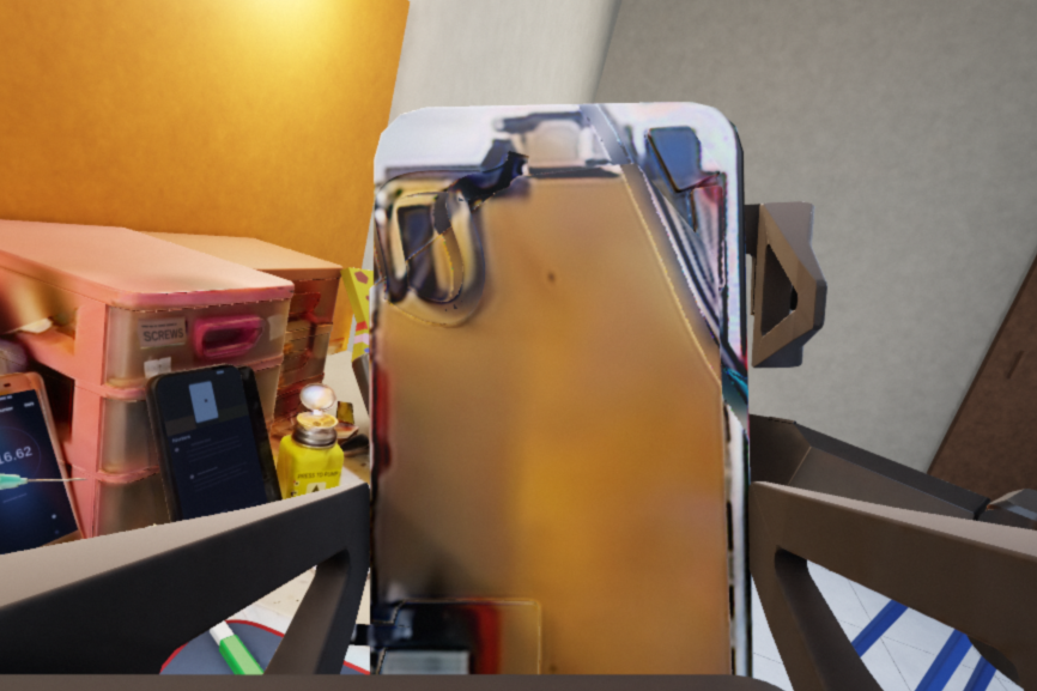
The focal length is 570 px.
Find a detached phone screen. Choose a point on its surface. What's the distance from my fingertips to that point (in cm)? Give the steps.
Where the fingertips would meet: at (558, 512), depth ≈ 11.3 cm
Detached phone screen: at (622, 220), depth ≈ 11.2 cm
Ahead = object depth - fingertip depth = 11.2 - 11.3 = -0.1 cm
Right of the fingertips ≈ 1.2 cm
Down from the fingertips ≈ -5.7 cm
Total distance = √(ahead² + right² + down²) = √((-0.1)² + 1.2² + (-5.7)²) = 5.8 cm
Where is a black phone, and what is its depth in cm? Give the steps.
Pixel: (199, 416)
Edge pixels: (155, 450), (252, 431)
Apparent size = √((252 - 155)² + (450 - 431)²) = 99 px
Actual size ≈ 7.5 cm
Depth = focal length × actual size / apparent size = 570 × 7.5 / 99 = 43.2 cm
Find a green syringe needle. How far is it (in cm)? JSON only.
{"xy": [1, 480], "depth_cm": 19.2}
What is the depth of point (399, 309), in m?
0.112
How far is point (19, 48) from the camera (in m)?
0.462
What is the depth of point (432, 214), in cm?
11.4
